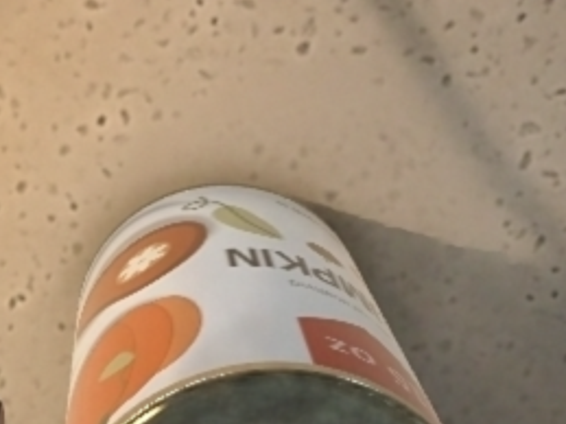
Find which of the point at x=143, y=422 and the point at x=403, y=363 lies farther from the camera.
the point at x=403, y=363
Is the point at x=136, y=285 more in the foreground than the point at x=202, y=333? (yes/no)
no
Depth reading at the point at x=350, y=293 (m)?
0.249 metres
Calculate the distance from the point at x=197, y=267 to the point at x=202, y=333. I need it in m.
0.033 metres
